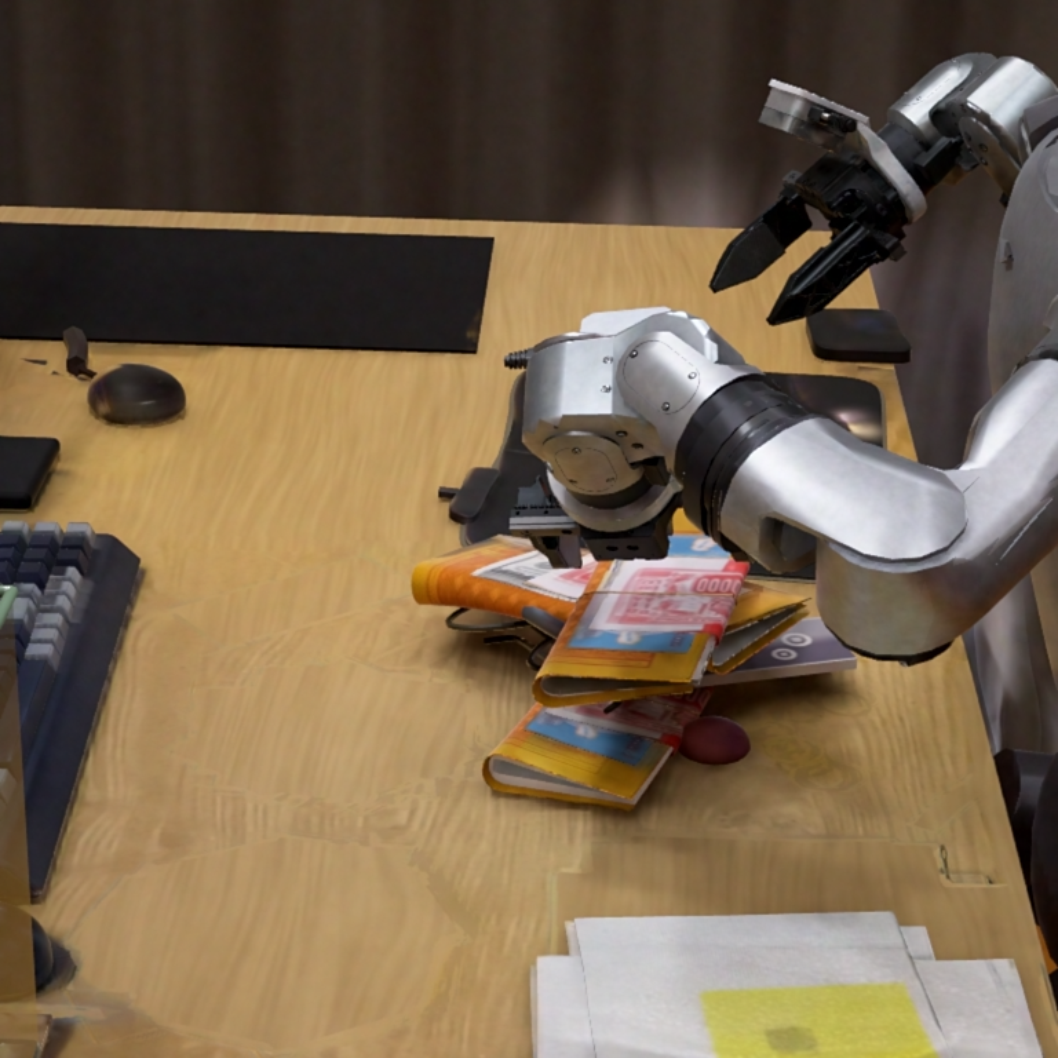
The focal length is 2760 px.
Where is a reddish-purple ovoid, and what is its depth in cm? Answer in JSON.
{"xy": [701, 745], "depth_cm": 142.8}
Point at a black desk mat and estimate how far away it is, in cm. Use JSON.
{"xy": [263, 288], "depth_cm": 211.2}
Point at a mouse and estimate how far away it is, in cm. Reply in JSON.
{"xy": [145, 383], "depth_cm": 185.4}
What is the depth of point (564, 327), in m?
2.06
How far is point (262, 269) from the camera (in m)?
2.15
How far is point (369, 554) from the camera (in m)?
1.67
